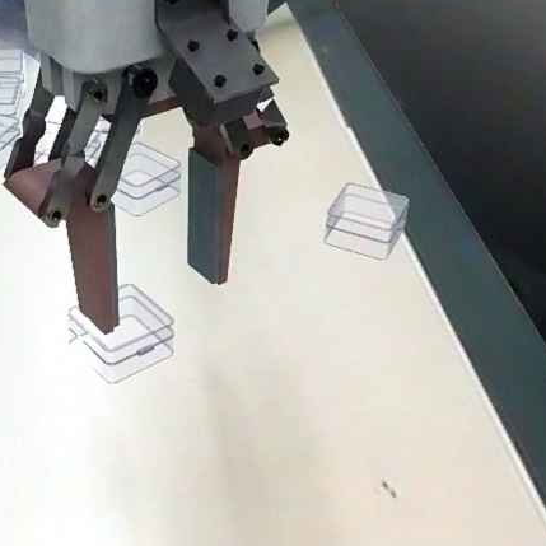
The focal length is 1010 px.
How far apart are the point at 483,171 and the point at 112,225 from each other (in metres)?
0.329

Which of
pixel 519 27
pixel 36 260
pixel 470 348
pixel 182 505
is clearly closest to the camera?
pixel 182 505

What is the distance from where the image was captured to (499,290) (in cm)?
52.8

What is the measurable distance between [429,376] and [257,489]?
108mm

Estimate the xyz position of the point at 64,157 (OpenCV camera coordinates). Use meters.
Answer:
(-0.071, -0.040, 0.344)

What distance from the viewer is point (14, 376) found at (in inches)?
17.73

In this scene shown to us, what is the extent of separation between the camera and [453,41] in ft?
2.646

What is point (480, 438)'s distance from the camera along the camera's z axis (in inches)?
17.30

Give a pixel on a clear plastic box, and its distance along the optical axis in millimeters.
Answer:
(359,210), 543 millimeters

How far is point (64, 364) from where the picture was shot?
1.505ft

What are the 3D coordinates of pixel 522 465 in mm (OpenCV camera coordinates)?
(106, 81, 428)

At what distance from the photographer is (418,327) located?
0.498 metres

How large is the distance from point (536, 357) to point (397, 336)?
6.7 centimetres

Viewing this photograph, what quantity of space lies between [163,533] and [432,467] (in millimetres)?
116

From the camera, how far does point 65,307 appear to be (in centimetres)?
49.2

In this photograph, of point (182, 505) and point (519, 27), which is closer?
point (182, 505)

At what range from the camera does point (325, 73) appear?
2.382 feet

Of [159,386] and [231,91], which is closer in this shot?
[231,91]
